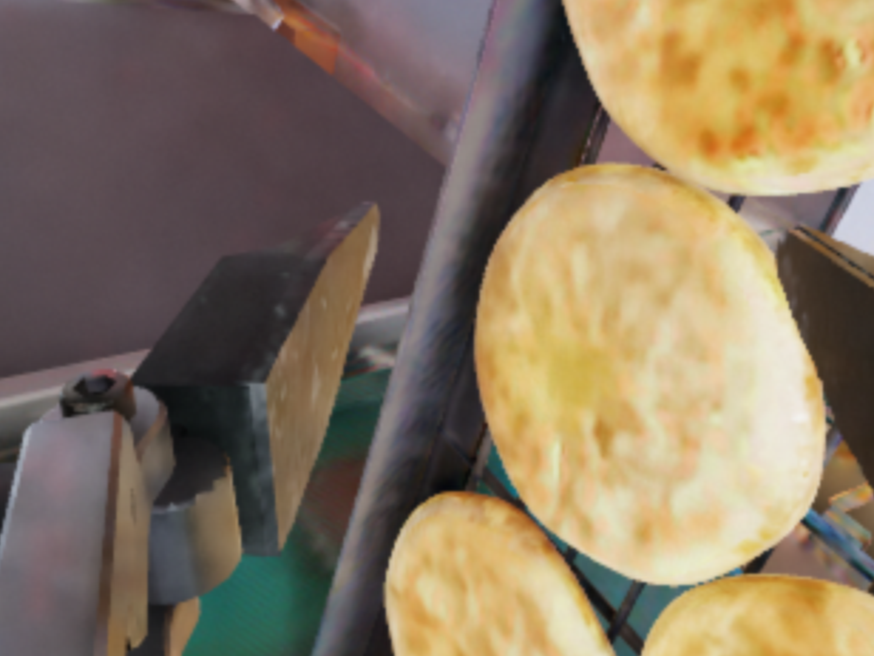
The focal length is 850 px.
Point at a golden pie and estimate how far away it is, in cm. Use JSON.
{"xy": [600, 333], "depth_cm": 23.2}
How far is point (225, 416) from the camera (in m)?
0.076
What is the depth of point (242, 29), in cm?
126.8
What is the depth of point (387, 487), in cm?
34.1
